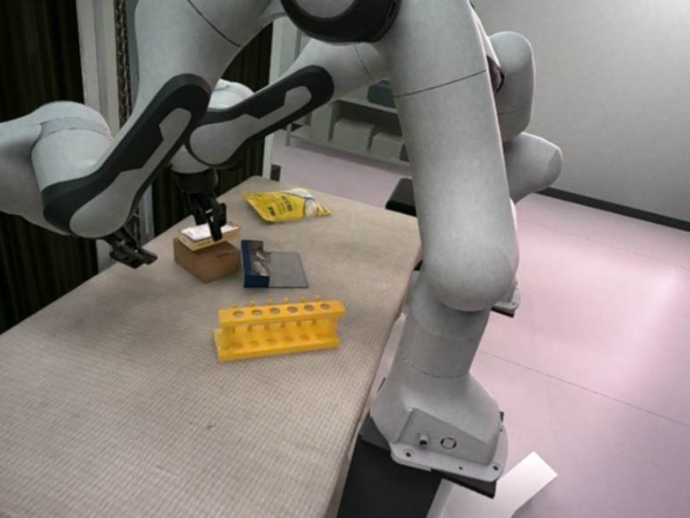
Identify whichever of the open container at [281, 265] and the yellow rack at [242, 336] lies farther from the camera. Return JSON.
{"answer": "open container"}
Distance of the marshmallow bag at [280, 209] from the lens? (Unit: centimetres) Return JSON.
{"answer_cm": 130.8}
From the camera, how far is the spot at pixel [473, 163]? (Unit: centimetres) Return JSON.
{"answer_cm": 51.1}
